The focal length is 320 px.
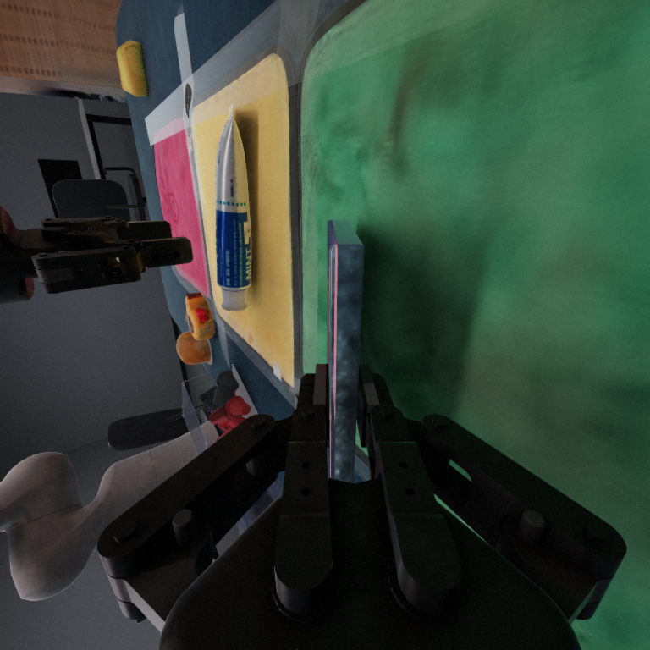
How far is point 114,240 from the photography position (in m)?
0.253

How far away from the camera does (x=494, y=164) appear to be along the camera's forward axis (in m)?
0.131

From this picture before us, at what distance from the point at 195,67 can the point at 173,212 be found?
1.011 ft

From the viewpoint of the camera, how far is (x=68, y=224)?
0.886 ft

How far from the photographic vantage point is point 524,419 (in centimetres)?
14.4

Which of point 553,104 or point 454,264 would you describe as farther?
point 454,264

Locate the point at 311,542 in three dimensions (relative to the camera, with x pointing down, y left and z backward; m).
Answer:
(0.047, 0.003, -0.070)

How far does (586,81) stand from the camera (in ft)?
0.338

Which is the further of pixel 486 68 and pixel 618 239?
pixel 486 68

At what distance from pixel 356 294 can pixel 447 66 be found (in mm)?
106

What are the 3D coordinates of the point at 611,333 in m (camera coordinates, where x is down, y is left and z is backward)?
(0.003, -0.099, -0.111)

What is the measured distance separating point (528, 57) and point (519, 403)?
134 millimetres

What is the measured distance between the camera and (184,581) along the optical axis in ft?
0.250

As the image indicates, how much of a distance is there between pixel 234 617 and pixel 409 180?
177mm

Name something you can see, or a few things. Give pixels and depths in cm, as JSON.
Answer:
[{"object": "pink mat", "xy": [175, 158], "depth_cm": 54.0}, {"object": "orange tape measure", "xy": [206, 325], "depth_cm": 56.7}, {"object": "yellow sponge", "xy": [132, 64], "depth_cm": 57.7}, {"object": "toothpaste tube", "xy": [230, 183], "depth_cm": 29.8}]

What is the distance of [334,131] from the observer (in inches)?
7.96

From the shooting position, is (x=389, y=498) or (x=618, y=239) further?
(x=618, y=239)

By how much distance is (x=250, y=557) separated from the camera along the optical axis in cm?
7.5
